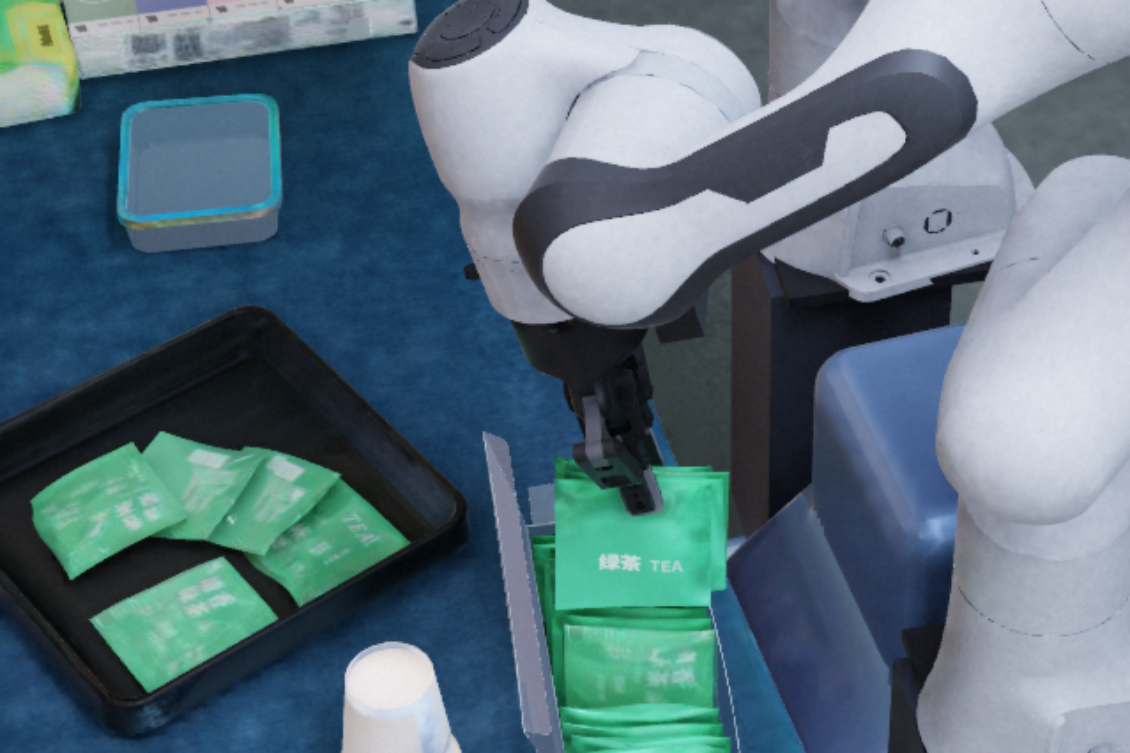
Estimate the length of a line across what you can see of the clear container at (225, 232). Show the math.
Physical size ≈ 10.6 cm
Edges: (131, 240), (277, 225)
Size in pixels = sqrt((277 - 131)^2 + (240 - 225)^2) = 147 px
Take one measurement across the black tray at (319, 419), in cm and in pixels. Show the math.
Physical size ≈ 28.1 cm
Edges: (10, 614), (371, 406)
Size in pixels = sqrt((371 - 10)^2 + (614 - 406)^2) = 417 px
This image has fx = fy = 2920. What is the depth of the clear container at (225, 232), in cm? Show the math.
Depth = focal length * physical size / size in pixels = 2920 * 10.6 / 147 = 210.6 cm
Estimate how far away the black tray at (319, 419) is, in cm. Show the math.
Depth = focal length * physical size / size in pixels = 2920 * 28.1 / 417 = 196.8 cm
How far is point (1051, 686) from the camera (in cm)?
175.2
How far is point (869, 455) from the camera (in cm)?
200.8
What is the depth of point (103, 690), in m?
1.805
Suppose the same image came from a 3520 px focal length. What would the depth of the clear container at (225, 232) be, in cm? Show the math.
Depth = focal length * physical size / size in pixels = 3520 * 10.6 / 147 = 253.8 cm
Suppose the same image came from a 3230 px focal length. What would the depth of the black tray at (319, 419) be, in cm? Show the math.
Depth = focal length * physical size / size in pixels = 3230 * 28.1 / 417 = 217.7 cm
